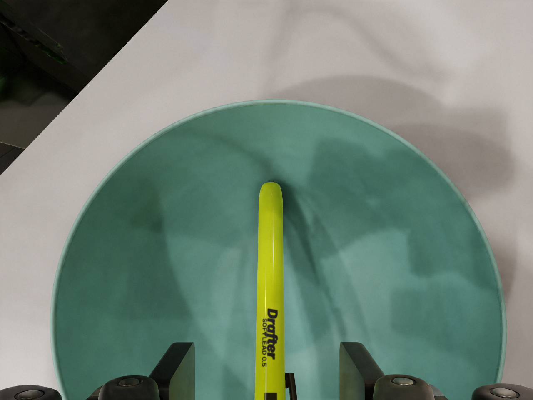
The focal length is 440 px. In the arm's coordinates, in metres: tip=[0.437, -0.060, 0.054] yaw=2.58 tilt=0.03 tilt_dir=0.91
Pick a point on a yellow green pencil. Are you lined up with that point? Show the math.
Yellow green pencil: pixel (271, 216)
Spot straight below the gripper: (266, 333)
Offset right in the picture ≈ 0.002 m
Offset up in the picture ≈ 0.049 m
Picture right, in the arm's axes = (cos(yaw), sin(yaw)) = (cos(2.58), sin(2.58)) = (-0.846, 0.533)
Picture up, in the arm's axes = (-sin(yaw), cos(yaw)) = (-0.533, -0.846)
Move = offset right * picture right + offset up * picture up = 0.002 * (-0.846, 0.533) + 0.049 * (-0.533, -0.846) = (-0.028, -0.040) m
New position = tip + move = (0.437, -0.060) + (-0.028, -0.040) = (0.409, -0.100) m
Length of the move = sqrt((-0.028)^2 + (-0.040)^2) = 0.049 m
Lined up (within 0.02 m)? 0.049 >= 0.02, so no
